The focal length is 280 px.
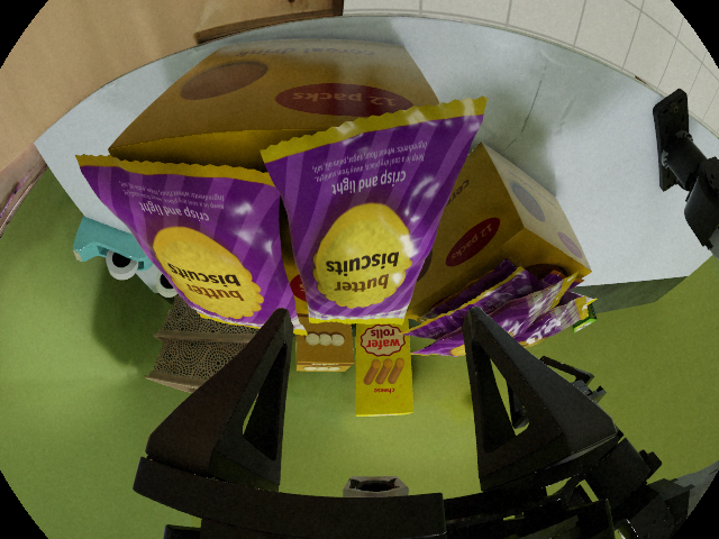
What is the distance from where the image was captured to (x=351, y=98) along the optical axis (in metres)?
0.110

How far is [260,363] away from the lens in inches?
3.11

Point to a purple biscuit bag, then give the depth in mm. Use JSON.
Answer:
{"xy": [363, 194], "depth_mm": 102}

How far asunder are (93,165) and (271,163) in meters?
0.087

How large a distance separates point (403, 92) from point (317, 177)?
7.1 cm

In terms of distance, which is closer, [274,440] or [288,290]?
[274,440]

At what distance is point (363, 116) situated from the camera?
102 mm

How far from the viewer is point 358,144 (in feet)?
0.294

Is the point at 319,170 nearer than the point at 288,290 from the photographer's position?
Yes

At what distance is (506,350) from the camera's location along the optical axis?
82mm

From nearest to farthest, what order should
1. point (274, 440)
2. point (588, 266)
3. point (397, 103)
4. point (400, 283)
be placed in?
point (274, 440)
point (397, 103)
point (400, 283)
point (588, 266)

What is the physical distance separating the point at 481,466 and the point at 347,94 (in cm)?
16.9

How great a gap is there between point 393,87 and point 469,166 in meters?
0.187

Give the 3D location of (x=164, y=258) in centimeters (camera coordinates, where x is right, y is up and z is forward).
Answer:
(-10.2, 0.6, 12.4)

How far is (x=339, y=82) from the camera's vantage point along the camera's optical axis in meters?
0.121

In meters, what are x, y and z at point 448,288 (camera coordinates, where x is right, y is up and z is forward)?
(0.093, -0.019, 0.286)

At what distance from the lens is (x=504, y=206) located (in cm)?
22.5

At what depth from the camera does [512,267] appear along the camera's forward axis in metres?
0.237
